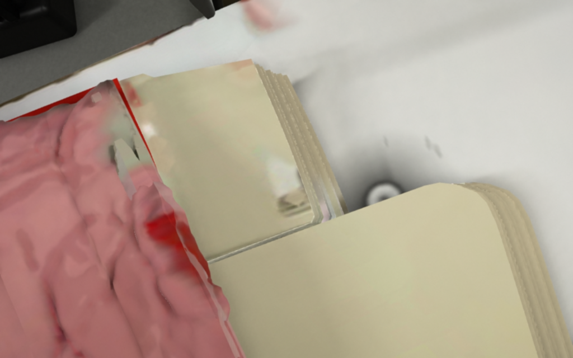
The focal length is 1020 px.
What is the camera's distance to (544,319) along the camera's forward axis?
1.354ft

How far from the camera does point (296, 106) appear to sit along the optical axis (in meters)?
0.467

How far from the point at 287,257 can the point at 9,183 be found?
0.406 ft

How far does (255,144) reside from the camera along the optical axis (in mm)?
444

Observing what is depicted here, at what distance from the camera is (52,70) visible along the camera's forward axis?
135.2cm

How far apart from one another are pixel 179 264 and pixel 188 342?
0.031 m

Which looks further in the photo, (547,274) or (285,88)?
(285,88)

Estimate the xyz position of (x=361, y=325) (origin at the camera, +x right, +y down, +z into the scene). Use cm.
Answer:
(3.1, 6.0, 42.0)

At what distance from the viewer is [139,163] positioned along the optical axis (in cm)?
42.3

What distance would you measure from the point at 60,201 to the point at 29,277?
34 millimetres

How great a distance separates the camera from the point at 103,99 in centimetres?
43.6

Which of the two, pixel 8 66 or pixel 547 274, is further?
pixel 8 66

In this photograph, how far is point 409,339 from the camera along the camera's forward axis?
41.4 cm

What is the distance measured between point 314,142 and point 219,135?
0.045m

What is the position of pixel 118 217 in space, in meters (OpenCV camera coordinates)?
(-0.069, 0.016, 0.422)

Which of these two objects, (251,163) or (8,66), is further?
(8,66)

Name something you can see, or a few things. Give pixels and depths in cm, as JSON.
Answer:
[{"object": "box sheet", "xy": [544, 315], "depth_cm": 41.3}]

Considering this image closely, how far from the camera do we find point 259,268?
436 millimetres
